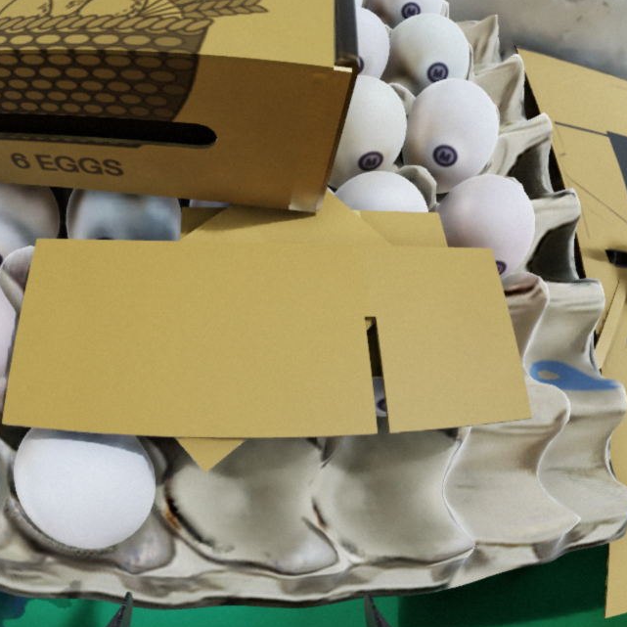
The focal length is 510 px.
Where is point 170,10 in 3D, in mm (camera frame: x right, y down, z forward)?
(-32, -69, 100)

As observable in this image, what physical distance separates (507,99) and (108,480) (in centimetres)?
27.3

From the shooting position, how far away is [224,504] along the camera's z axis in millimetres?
178

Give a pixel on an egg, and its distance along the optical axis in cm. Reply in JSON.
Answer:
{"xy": [89, 506], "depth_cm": 12.0}

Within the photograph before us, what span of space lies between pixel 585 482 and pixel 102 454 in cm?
19.4

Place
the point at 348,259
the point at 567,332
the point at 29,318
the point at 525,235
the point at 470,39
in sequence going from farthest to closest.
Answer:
1. the point at 470,39
2. the point at 567,332
3. the point at 525,235
4. the point at 348,259
5. the point at 29,318

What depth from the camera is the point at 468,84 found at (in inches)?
7.78

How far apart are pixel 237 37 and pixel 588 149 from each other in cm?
28.2

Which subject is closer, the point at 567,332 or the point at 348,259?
the point at 348,259

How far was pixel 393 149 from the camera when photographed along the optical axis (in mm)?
199

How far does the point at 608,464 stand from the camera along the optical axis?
0.201 meters

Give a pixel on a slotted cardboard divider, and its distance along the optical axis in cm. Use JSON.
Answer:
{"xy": [283, 347], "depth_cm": 13.5}

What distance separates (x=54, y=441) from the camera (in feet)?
0.401

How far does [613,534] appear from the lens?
184mm

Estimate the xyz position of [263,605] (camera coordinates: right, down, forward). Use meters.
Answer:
(-0.013, 0.097, 0.151)

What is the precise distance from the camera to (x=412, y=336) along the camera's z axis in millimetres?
143

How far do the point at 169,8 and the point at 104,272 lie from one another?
74mm

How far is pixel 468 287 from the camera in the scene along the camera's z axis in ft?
0.504

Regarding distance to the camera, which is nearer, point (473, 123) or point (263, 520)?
point (263, 520)
